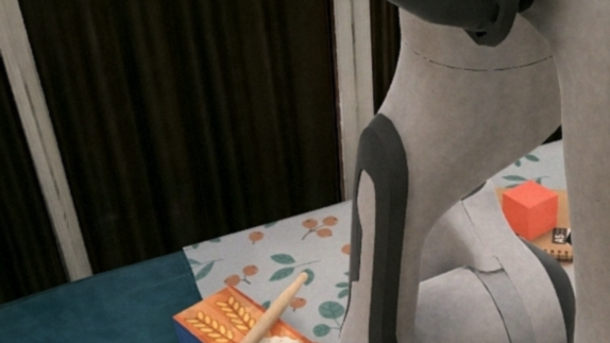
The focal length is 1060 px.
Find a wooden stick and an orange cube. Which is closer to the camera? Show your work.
Wooden stick: pixel (266, 320), depth ≈ 116.9 cm
Orange cube: pixel (530, 203), depth ≈ 131.9 cm
Depths: 116.9 < 131.9
Closer to the camera: wooden stick
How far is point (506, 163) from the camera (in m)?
0.649
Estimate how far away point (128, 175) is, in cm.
165.4
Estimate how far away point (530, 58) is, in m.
0.594
